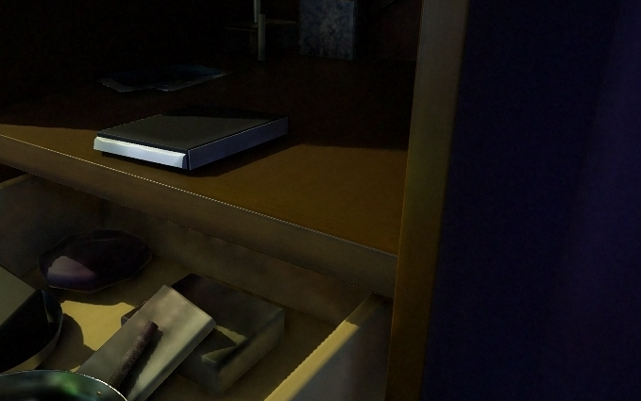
Prompt: whether the dark blue flat rectangle at (122, 78) is farther from the viewer than the small box at (322, 33)
Return a boolean.
Response: False

Prompt: Determine whether the spot at (113, 158) is positioned farther from the camera than the spot at (138, 27). Return a boolean.
Response: False

Prompt: Which is nearer in depth, the spot at (441, 360) or the spot at (531, 233)?
Response: The spot at (441, 360) is nearer.

Prompt: how far away is the spot at (262, 236) from the camera in this shot
(Unit: m) Roughly is fine.
Response: Roughly 0.28 m from the viewpoint.

Prompt: Under 0.17 m from the camera, the spot at (499, 220)? Return a boolean.
Response: False

Prompt: Find the real distance, not the image one, between the small box at (322, 33) and the dark blue flat rectangle at (122, 78). (Unit: m) Roughly is fine.
Response: Best guess: 0.22 m.

Prompt: Please tell me the depth of the spot at (311, 46) as seen from the camera. (Unit: m) Roughly is fine.
Response: It's 0.63 m away.

